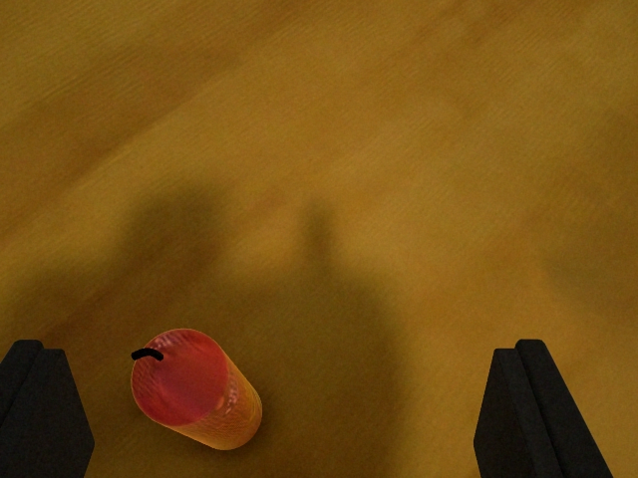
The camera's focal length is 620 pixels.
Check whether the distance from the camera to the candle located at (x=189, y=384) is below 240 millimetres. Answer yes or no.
yes
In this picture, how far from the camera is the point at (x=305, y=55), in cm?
approximately 29 centimetres
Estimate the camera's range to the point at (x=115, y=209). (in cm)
approximately 27 centimetres
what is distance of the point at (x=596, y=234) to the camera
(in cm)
approximately 25 centimetres
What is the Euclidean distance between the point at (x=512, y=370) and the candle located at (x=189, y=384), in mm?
approximately 95 millimetres
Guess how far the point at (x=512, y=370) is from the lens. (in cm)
approximately 8 centimetres
